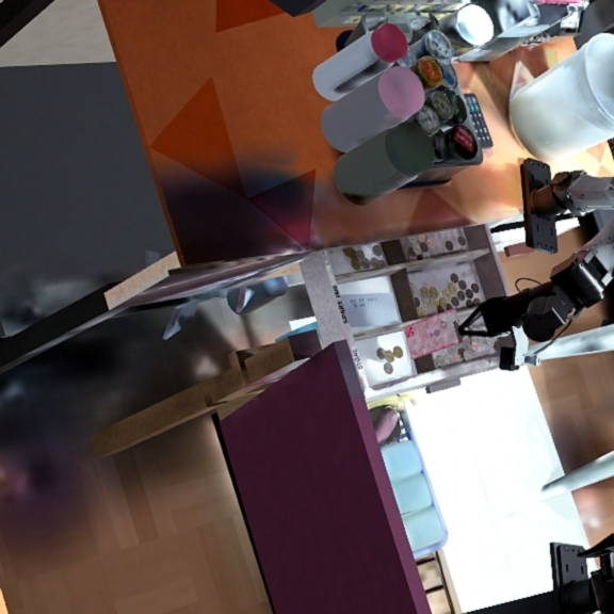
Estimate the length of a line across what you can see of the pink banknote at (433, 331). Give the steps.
True size ≈ 6.5 cm
Edge pixels: (428, 317), (440, 350)
Size in pixels = √((440 - 428)² + (350 - 317)²) = 35 px
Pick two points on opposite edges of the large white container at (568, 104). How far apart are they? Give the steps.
True size ≈ 18.5 cm
Edge pixels: (555, 65), (608, 139)
Size in pixels = √((608 - 555)² + (139 - 65)²) = 91 px
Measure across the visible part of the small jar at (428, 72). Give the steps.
True size ≈ 6.3 cm
Edge pixels: (420, 58), (437, 87)
Size in pixels = √((437 - 420)² + (87 - 58)²) = 34 px
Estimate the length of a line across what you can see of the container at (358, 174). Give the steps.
True size ≈ 10.1 cm
Edge pixels: (357, 146), (384, 194)
Size in pixels = √((384 - 357)² + (194 - 146)²) = 55 px
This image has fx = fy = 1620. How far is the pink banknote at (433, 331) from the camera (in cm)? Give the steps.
Distance from the camera = focal length × true size / size in pixels = 1620 × 6.5 / 35 = 300.9 cm
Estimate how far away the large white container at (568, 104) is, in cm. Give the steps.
Distance from the camera = focal length × true size / size in pixels = 1620 × 18.5 / 91 = 329.3 cm
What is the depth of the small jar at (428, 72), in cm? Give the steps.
Distance from the camera = focal length × true size / size in pixels = 1620 × 6.3 / 34 = 300.2 cm
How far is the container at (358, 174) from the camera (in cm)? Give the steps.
Distance from the camera = focal length × true size / size in pixels = 1620 × 10.1 / 55 = 297.5 cm
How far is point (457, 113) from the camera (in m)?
3.09
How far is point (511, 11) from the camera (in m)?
3.15
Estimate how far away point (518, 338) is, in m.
2.86
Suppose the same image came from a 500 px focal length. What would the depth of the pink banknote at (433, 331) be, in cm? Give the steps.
Distance from the camera = focal length × true size / size in pixels = 500 × 6.5 / 35 = 92.9 cm
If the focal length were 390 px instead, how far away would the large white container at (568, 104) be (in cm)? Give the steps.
Distance from the camera = focal length × true size / size in pixels = 390 × 18.5 / 91 = 79.3 cm
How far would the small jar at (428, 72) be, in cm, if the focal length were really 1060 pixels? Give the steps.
Distance from the camera = focal length × true size / size in pixels = 1060 × 6.3 / 34 = 196.4 cm
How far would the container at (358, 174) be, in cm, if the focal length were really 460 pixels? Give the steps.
Distance from the camera = focal length × true size / size in pixels = 460 × 10.1 / 55 = 84.5 cm
